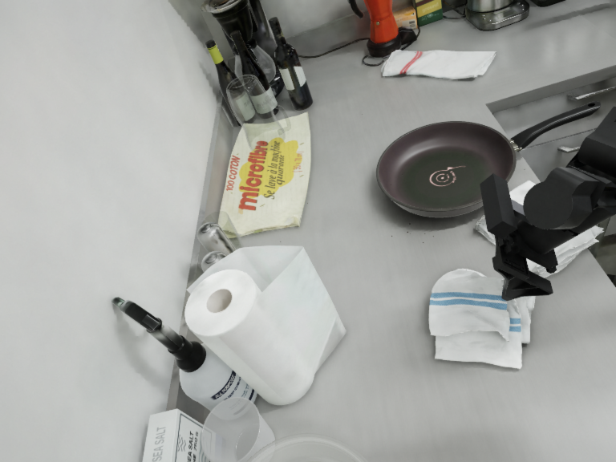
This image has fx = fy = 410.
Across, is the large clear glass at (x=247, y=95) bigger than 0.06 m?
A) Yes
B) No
A
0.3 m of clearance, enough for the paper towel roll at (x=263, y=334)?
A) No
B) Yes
B
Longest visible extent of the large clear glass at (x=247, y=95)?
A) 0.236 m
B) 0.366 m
A
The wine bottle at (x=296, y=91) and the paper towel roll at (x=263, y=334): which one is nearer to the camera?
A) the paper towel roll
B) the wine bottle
A
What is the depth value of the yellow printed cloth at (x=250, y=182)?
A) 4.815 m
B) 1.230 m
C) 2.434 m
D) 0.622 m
B
